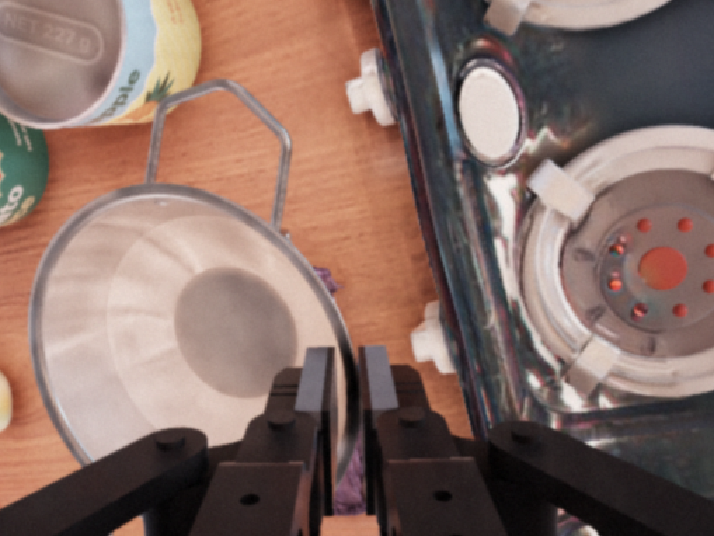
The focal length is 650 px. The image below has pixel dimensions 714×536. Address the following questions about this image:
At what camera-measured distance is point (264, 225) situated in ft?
0.481

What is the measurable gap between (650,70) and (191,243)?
5.46 inches

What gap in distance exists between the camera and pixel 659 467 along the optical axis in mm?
209

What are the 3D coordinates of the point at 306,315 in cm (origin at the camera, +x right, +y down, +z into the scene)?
(-1.4, 1.3, 18.1)

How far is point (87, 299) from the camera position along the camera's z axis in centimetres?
18.8

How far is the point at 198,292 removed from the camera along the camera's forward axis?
0.633 feet

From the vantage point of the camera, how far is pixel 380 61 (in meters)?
0.210

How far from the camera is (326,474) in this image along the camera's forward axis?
4.91 inches

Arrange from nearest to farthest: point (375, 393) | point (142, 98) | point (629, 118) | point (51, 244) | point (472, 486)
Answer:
point (472, 486), point (375, 393), point (51, 244), point (629, 118), point (142, 98)

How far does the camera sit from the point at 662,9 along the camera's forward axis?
0.596 feet

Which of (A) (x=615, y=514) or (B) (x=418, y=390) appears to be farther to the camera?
(B) (x=418, y=390)

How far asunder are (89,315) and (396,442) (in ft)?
0.393

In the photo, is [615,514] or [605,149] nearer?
[615,514]

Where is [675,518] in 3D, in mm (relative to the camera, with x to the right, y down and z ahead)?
(41, 32, 88)

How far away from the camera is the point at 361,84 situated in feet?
0.692

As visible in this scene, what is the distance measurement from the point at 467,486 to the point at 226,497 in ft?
0.103

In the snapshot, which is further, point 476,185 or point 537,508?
point 476,185

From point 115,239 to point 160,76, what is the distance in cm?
8.3

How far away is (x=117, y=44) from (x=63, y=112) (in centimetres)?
3.2

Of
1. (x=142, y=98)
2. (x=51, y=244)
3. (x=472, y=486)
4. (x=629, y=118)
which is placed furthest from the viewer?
(x=142, y=98)

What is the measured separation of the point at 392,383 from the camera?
13.3cm

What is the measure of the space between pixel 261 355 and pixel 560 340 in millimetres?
91

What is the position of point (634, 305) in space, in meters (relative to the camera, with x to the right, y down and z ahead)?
(0.082, 0.011, 0.197)
